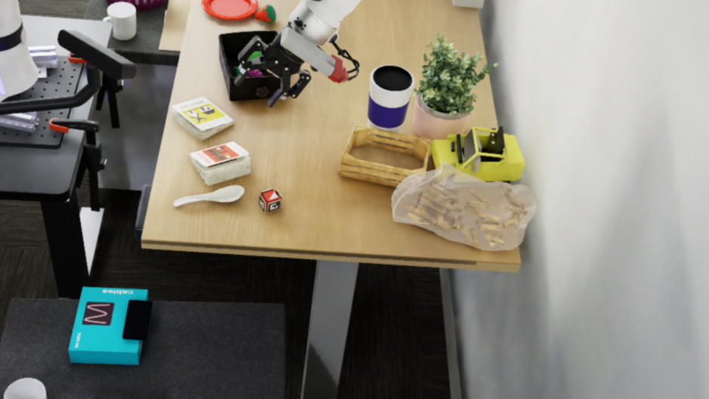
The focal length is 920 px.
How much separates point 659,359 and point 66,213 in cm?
152.5

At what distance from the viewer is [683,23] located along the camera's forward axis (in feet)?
4.04

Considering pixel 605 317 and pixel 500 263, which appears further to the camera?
pixel 500 263

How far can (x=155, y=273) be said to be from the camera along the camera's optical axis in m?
2.66

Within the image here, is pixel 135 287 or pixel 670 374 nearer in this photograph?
pixel 670 374

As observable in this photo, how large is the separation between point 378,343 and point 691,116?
4.985ft

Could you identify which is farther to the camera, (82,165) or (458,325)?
(458,325)

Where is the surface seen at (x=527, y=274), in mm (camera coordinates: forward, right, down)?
(1913, 360, 157)

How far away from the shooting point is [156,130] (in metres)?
2.66

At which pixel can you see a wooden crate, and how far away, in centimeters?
(382,168), 186.9 centimeters

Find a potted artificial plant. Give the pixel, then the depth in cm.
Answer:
(447, 81), 188.9 cm

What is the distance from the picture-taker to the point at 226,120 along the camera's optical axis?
1.97 metres

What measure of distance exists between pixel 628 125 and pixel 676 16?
0.20m

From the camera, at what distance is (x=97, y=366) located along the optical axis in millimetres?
1765

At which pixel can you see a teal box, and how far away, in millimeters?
[101, 347], 1746 millimeters

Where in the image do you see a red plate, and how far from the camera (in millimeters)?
[237,4], 2291 millimeters

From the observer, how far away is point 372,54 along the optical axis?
220.9 centimetres

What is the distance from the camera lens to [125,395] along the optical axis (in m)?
1.73

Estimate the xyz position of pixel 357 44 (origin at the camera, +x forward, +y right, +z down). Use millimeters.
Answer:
(2231, 6, -375)

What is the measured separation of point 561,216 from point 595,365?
13.06 inches

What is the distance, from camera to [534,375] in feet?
5.92
